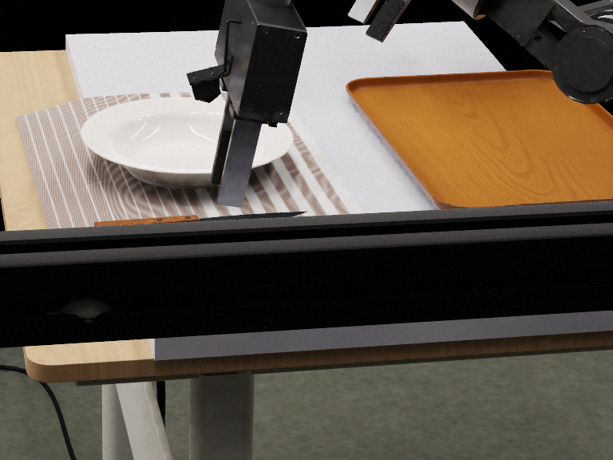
Pixel (136,235) or pixel (440,172): which one is farther away from the camera?
=> pixel (440,172)
Estimate how far from the lens pixel (61,441) is. [m]
=> 2.79 metres
What's the depth of pixel (471,343) in this frame? [m]
=> 1.67 metres
